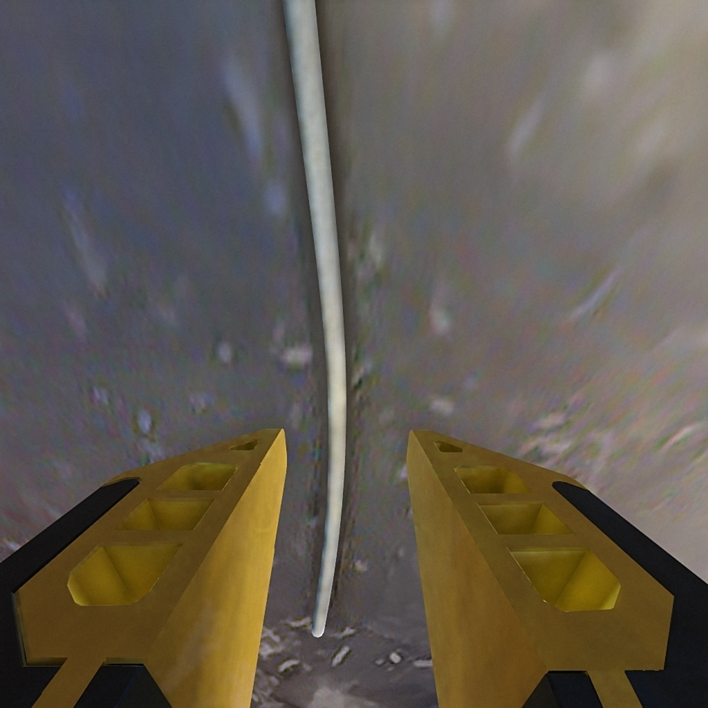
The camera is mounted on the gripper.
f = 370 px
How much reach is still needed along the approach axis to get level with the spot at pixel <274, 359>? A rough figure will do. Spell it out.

two centimetres

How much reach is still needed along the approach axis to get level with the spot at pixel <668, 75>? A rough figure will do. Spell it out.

one centimetre

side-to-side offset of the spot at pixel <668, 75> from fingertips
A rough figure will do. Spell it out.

right by six centimetres

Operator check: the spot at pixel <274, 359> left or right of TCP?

left

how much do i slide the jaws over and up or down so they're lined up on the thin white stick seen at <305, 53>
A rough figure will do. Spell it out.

left by one centimetre, up by eight centimetres

